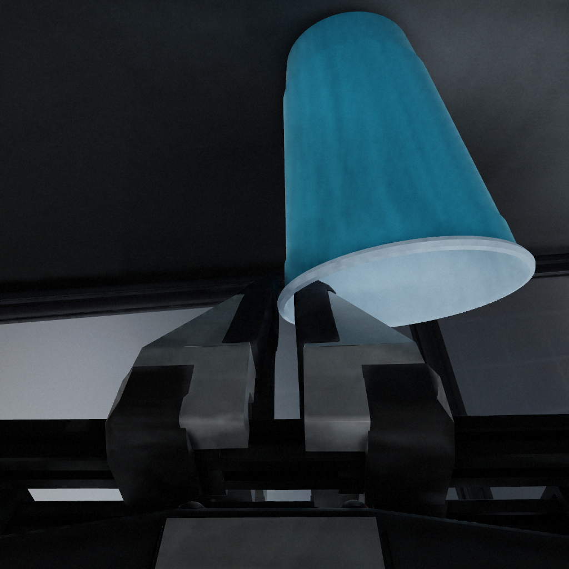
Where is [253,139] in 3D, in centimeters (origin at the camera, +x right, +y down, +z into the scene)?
(-1.7, -8.1, 24.2)

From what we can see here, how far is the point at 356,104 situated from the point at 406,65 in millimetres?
31

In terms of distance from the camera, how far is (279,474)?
86 mm

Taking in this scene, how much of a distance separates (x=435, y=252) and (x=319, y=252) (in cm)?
8.2

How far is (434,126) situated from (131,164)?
16.8 centimetres

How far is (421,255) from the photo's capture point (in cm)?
19.8

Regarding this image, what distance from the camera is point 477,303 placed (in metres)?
0.18

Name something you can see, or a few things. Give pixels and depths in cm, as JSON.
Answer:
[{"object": "blue cup", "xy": [380, 238], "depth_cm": 12.6}]

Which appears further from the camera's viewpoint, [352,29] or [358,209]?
[352,29]

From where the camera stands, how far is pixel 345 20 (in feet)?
0.57

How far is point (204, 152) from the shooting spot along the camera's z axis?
24.5cm

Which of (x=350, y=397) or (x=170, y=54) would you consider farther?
(x=170, y=54)

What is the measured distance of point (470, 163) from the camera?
15.0 cm

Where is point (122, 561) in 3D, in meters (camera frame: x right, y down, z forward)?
(-0.020, 0.034, 0.054)

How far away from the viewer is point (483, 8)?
190 mm

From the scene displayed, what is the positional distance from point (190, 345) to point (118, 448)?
0.079 feet

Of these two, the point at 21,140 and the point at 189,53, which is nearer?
the point at 189,53

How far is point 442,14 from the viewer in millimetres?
190
